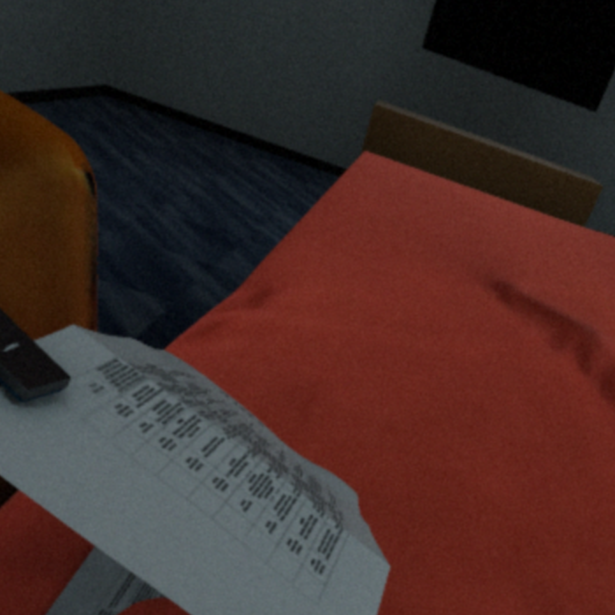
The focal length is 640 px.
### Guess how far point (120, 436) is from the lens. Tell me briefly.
12.1 inches or so.

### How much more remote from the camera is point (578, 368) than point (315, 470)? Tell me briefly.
I'd say 23.6 inches.

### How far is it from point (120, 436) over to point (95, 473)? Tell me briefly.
Just about 1.1 inches.

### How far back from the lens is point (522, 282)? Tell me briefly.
Close to 63.2 inches.

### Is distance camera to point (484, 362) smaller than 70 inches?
Yes.

